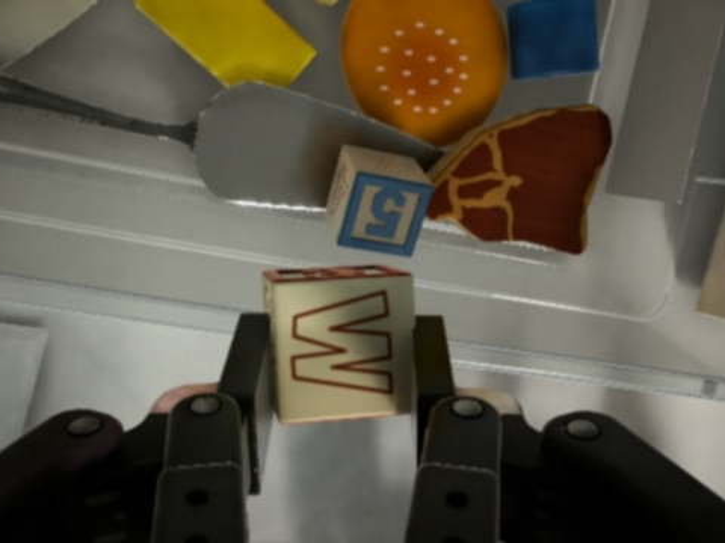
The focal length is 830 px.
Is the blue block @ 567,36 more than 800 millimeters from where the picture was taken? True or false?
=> False.
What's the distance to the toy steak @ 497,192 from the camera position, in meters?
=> 0.33 meters from the camera.
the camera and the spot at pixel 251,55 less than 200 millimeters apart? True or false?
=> False.
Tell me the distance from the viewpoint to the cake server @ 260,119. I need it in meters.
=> That's 0.31 meters.
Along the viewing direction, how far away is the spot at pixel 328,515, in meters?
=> Its depth is about 0.36 meters.
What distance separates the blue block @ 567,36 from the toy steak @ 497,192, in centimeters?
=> Close to 6 centimeters.
